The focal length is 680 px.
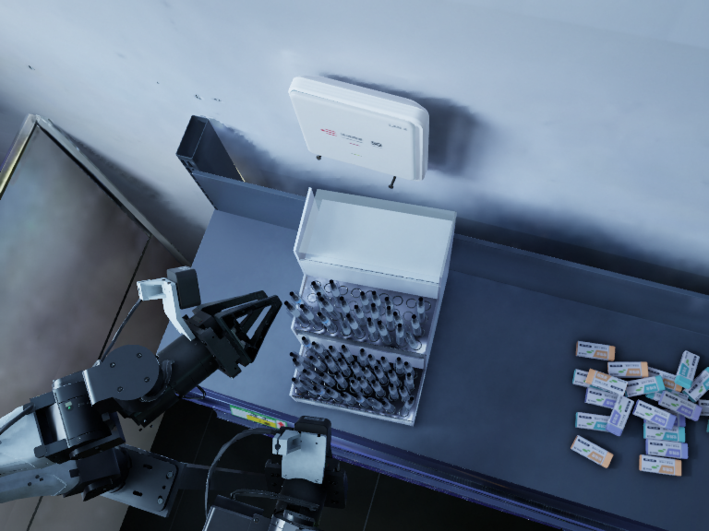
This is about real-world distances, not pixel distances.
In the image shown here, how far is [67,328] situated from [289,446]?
37.17 inches

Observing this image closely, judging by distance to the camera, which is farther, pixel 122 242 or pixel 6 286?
pixel 122 242

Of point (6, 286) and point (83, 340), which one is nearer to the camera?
point (6, 286)

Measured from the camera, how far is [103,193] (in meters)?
1.550

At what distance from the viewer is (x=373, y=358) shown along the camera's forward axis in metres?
0.920

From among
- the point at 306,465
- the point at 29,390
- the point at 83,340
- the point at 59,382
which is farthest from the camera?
the point at 83,340

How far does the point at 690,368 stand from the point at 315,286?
0.571 meters

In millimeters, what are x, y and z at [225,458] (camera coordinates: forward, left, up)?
(2260, 426, -640)

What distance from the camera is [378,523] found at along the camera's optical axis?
2154 mm

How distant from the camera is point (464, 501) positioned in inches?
84.69

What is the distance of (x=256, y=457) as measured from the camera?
225.2cm

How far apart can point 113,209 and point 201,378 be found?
96.5 cm

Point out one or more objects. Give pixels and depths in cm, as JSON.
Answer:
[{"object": "white wall router", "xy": [342, 120], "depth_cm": 82.5}]

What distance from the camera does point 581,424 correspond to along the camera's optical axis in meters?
0.989

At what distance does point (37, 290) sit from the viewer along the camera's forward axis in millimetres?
1402

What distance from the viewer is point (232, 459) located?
7.405 ft

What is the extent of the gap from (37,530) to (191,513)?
60.9 cm

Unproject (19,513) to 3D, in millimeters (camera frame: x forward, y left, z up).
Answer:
(1578, 773, -575)
